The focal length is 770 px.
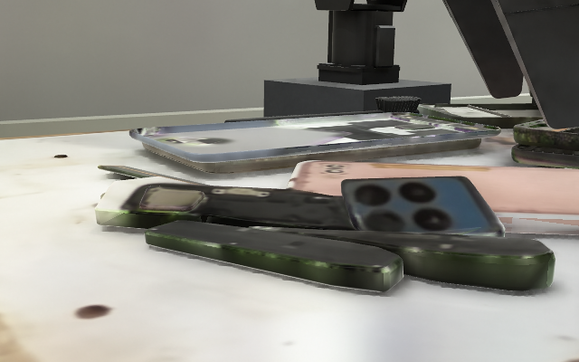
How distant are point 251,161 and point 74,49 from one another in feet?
3.280

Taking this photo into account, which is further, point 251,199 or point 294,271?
point 251,199

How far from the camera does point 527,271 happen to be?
17.4 centimetres

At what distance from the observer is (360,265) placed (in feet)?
0.570

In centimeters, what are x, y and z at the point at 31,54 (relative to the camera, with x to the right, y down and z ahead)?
(-40.2, -19.6, 119.3)

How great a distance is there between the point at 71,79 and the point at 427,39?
0.762 metres

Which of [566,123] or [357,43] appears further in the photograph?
[357,43]

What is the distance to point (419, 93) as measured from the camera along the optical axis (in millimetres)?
774

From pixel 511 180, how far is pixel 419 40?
1383 millimetres

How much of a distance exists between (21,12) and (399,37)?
757mm

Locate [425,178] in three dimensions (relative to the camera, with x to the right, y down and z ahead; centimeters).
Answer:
(4.0, -0.1, 22.8)

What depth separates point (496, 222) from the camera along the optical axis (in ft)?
0.691

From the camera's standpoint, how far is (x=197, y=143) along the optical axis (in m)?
0.335

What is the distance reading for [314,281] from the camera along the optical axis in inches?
7.05

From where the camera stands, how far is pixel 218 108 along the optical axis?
1.386 m

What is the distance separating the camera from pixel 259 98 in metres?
1.428

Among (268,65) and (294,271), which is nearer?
(294,271)
